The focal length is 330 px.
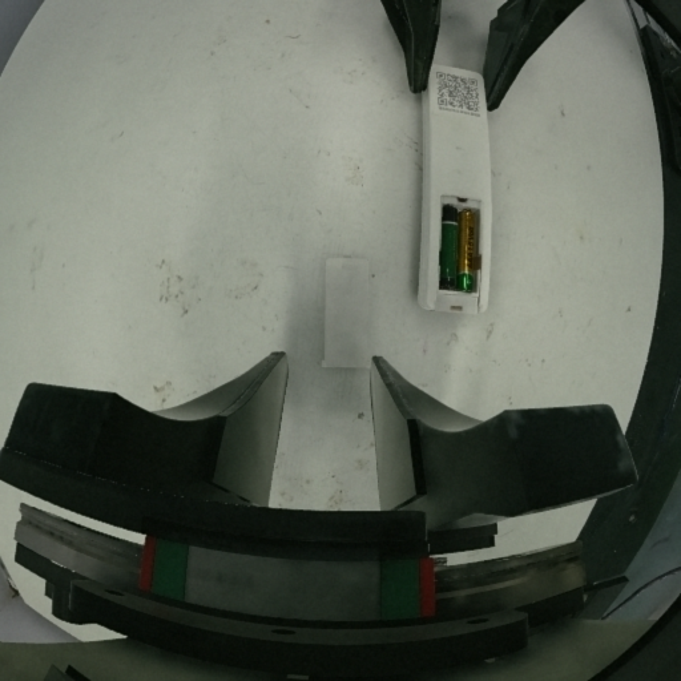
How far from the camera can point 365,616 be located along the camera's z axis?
0.077 ft

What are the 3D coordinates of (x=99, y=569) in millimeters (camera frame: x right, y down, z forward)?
(-30, 29, 27)

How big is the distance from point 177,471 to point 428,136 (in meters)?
0.185

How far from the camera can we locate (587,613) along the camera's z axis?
22.1 cm

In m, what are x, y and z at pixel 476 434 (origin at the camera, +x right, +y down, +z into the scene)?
(0.020, 0.014, 0.044)

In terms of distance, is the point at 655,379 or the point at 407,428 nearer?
the point at 407,428

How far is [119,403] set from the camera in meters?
0.037

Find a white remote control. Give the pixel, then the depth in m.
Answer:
(460, 170), 0.154 m

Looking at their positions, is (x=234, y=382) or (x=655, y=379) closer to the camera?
(x=234, y=382)

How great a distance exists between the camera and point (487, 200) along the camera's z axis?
15.5cm

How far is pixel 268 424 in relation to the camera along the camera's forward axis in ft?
0.381

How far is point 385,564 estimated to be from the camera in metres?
0.027

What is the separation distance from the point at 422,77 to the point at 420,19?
0.123ft

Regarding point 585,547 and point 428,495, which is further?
point 585,547

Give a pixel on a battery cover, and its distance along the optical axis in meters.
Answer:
(350, 273), 0.182 meters

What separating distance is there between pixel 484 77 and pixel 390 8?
7.2 cm

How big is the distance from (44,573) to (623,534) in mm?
412

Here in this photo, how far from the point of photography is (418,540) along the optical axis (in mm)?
28

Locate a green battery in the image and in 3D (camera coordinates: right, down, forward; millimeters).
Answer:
(444, 272), at (54, -35, 165)

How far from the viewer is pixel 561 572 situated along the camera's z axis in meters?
0.028
